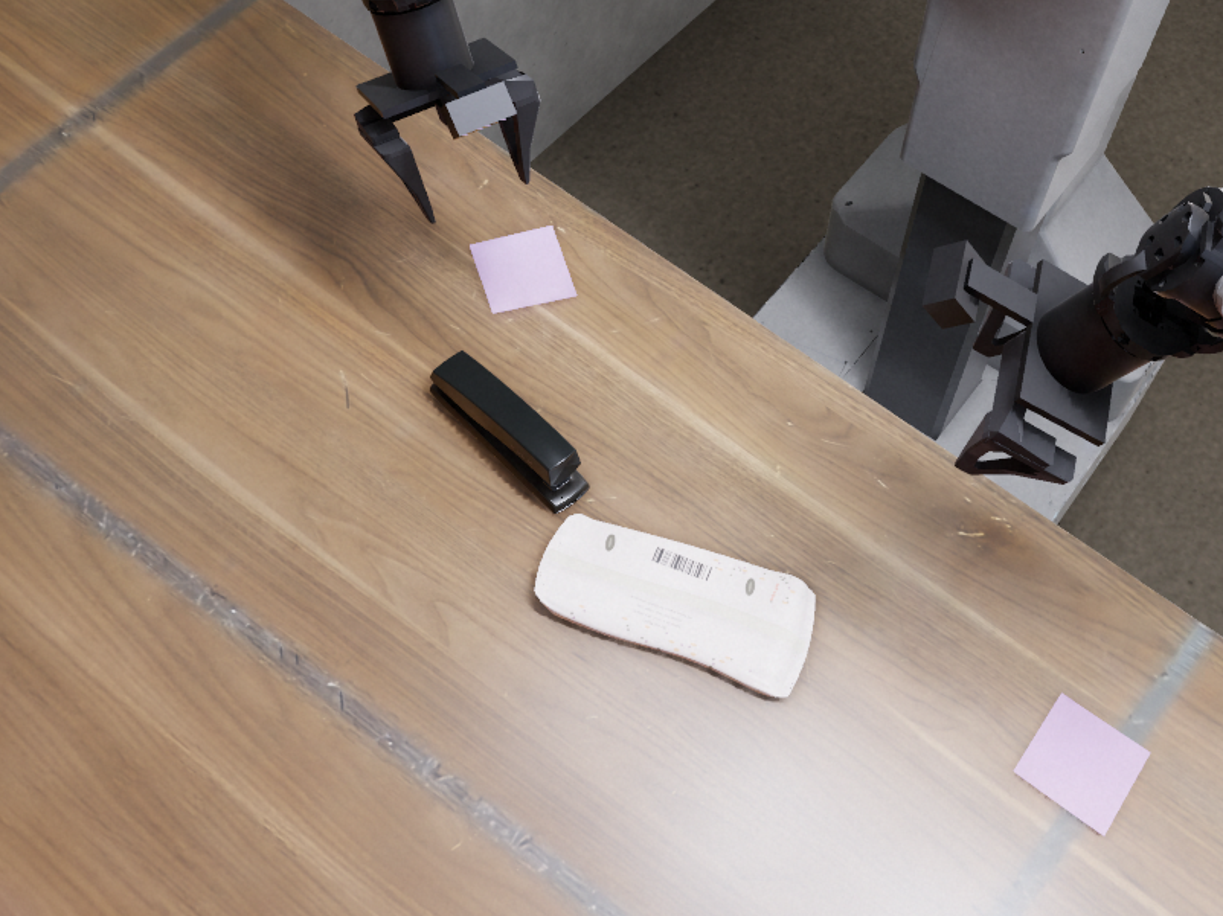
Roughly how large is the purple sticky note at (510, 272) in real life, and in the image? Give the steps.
True size ≈ 7.4 cm
Opposite edges: (480, 280), (564, 260)
Size in the image = √((564 − 480)² + (280 − 260)²) = 86 px
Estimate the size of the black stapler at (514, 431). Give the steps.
True size ≈ 15.6 cm
Opposite edges: (443, 362), (582, 497)
Size in the image = √((582 − 443)² + (497 − 362)²) = 194 px
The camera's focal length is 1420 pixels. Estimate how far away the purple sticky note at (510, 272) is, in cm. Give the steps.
Depth = focal length × true size ÷ size in the image = 1420 × 7.4 ÷ 86 = 122.2 cm
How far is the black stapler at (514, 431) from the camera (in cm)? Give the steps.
Depth = focal length × true size ÷ size in the image = 1420 × 15.6 ÷ 194 = 114.2 cm
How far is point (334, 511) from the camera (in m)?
1.115
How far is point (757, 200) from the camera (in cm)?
238.5
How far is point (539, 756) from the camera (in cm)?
103.9
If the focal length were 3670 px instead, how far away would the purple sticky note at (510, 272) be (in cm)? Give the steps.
Depth = focal length × true size ÷ size in the image = 3670 × 7.4 ÷ 86 = 315.8 cm
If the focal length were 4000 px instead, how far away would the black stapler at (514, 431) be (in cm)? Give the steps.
Depth = focal length × true size ÷ size in the image = 4000 × 15.6 ÷ 194 = 321.6 cm
